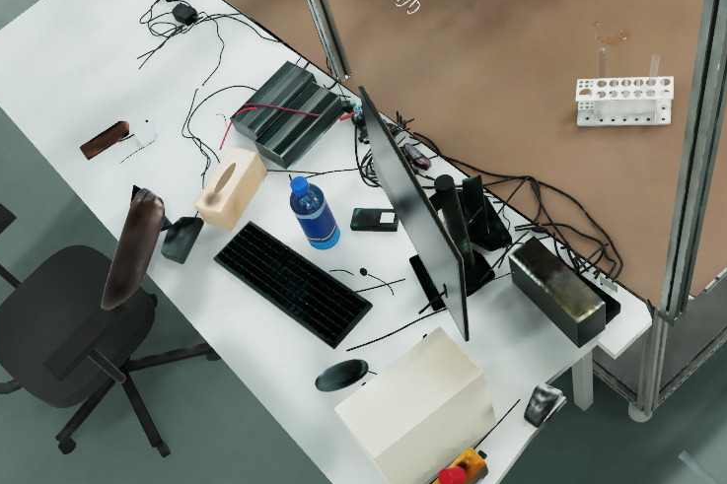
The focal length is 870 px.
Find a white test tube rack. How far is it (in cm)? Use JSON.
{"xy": [638, 108], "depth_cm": 217.8}
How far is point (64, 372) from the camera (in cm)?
231.9
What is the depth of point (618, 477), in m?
2.49
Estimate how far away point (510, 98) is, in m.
2.33
